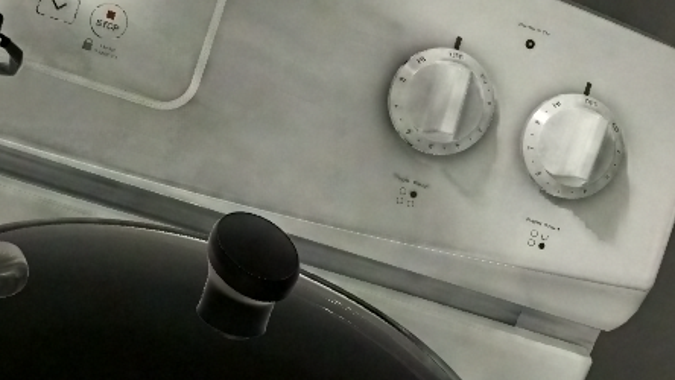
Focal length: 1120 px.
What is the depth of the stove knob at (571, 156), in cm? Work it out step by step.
Physical size: about 5.4 cm
Opposite edges: (571, 94), (571, 199)
Size in the image = 199 - 94 = 105 px
Depth = focal length * physical size / size in the image = 1120 * 5.4 / 105 = 57.6 cm
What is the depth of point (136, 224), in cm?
51.4
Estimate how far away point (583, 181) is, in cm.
55.1
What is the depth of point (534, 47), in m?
0.575
